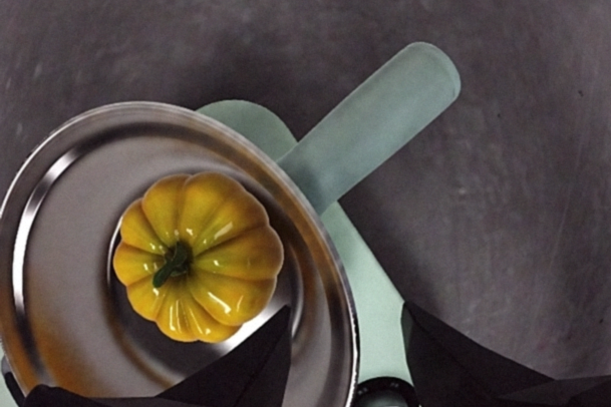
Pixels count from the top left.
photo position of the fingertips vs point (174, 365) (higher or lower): higher
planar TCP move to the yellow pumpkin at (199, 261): 2 inches to the left, 1 inch up
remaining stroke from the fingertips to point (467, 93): 6 inches
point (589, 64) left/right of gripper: right
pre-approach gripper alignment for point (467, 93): 5 inches to the right, 4 inches up
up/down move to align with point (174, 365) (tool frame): 3 inches down
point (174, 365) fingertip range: 5 inches
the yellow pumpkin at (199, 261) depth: 5 inches
